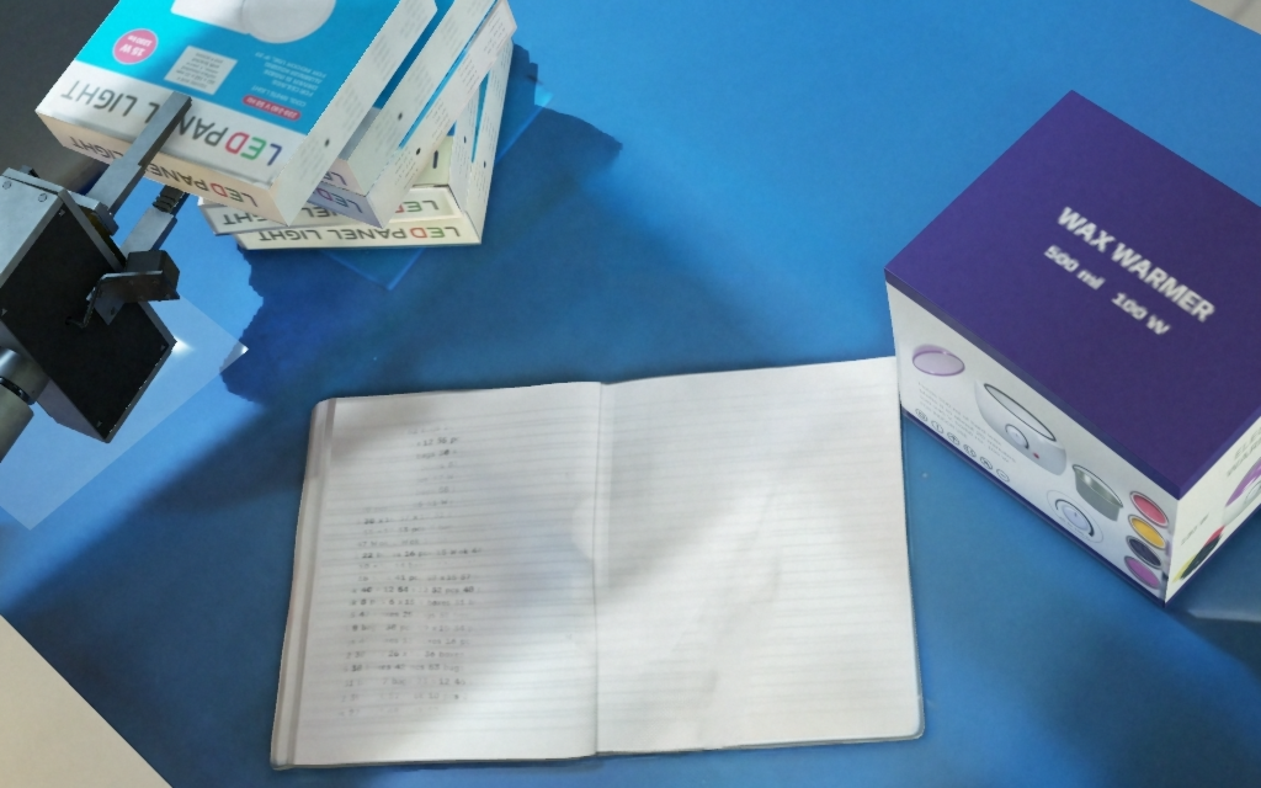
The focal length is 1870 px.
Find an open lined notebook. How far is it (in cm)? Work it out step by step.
Position in the image: (622, 591)
Opposite edges: (290, 593), (907, 547)
Apparent span = sqrt((907 - 290)^2 + (593 - 547)^2) = 619 px
Real span: about 37.9 cm
Distance = focal length * real span / apparent span = 1870 * 37.9 / 619 = 114.5 cm
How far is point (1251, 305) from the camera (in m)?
0.958
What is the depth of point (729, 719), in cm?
106.8
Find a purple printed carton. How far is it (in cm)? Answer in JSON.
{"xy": [1100, 307], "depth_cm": 97.5}
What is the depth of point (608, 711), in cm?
108.5
